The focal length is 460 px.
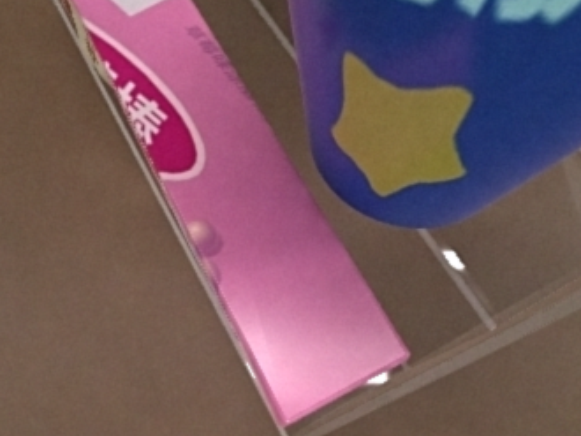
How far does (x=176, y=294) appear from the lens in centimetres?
23.3

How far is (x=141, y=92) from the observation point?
0.123 m

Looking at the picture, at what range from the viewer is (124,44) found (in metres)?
0.130

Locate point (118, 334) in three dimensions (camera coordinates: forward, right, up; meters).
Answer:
(0.225, -0.089, -0.062)

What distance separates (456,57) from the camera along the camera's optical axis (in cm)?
5.4

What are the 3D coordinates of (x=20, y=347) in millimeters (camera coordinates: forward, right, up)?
(225, -142, -69)

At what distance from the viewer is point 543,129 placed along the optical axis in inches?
2.52

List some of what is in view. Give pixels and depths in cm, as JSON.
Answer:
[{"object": "small pink package", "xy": [266, 241], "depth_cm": 10.5}]

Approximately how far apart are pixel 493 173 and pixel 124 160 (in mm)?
231

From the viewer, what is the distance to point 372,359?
0.309ft

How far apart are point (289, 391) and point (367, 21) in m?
0.068

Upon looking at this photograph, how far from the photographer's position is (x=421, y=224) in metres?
0.108

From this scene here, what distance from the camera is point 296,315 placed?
0.098m

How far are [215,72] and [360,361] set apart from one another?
8.4cm
